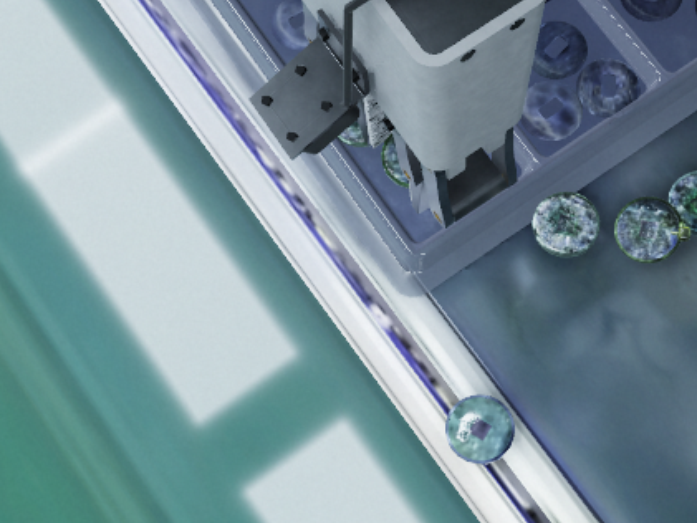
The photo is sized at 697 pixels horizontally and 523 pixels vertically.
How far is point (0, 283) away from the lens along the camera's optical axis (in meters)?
0.629

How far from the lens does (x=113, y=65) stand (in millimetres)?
652

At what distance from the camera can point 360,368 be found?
60.6 centimetres

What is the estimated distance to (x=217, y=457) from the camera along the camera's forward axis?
601 mm

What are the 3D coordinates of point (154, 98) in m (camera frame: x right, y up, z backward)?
(-0.088, 0.074, -0.646)

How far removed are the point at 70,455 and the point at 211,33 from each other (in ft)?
0.652

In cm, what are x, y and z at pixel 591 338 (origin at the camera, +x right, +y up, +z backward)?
(10.3, -3.2, -60.1)

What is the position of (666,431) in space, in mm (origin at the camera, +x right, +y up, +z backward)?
(131, -70, -588)

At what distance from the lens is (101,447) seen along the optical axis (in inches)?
23.86

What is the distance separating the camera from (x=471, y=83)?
416 mm

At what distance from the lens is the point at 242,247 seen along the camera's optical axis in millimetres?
625

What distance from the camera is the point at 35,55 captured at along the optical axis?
0.657 m

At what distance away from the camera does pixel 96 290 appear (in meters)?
0.624
